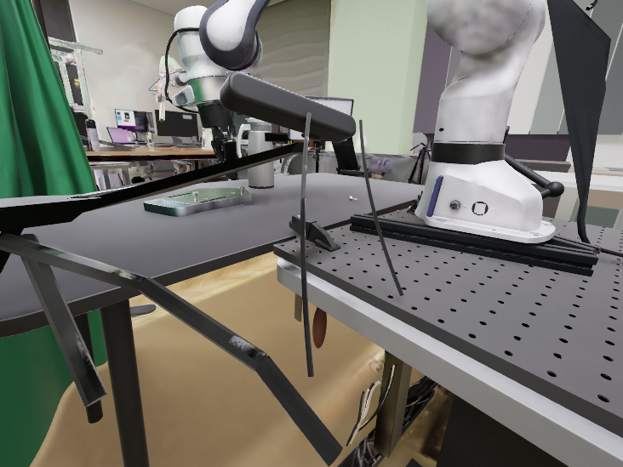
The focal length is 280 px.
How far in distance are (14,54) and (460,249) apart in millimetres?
1276

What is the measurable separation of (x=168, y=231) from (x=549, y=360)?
0.561 meters

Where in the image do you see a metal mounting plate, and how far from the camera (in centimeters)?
(186, 205), 64.3 centimeters

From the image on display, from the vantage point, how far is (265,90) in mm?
296

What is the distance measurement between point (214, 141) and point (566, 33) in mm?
686

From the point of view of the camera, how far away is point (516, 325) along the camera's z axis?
28.8 centimetres

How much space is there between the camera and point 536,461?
23.18 inches

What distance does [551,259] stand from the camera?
42.1 centimetres

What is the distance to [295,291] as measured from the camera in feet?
1.371

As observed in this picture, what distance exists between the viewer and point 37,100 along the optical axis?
2.794 feet

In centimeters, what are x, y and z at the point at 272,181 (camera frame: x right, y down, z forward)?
(-14.3, -18.9, 103.0)

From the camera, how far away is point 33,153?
87.4cm

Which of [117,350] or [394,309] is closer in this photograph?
[394,309]

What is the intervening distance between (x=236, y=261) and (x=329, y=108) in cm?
26.3

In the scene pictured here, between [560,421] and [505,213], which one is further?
[505,213]

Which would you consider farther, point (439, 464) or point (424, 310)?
point (439, 464)

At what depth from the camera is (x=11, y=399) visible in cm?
72.8

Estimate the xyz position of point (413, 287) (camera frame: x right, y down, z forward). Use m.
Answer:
(0.126, 0.068, 0.354)
